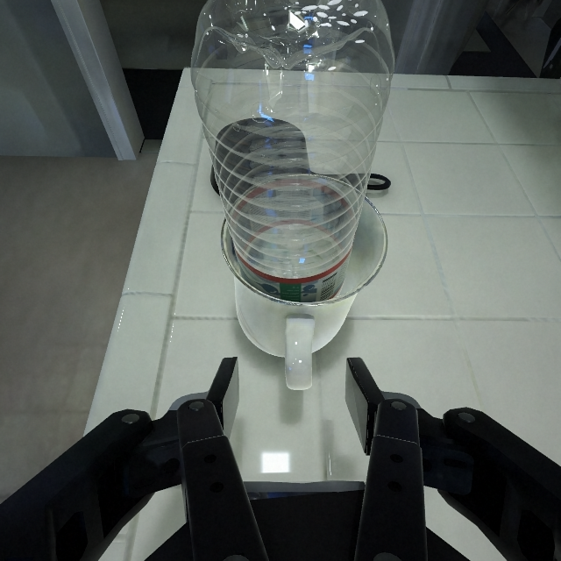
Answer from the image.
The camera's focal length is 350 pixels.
The real-world distance between the surface at 303,405 and the surface at 434,157 is approximately 0.30 m.
The real-world distance between the surface at 182,424 and the surface at 266,423 is approximately 0.14 m.
The surface at 554,234 and the surface at 197,198 are 0.34 m apart.
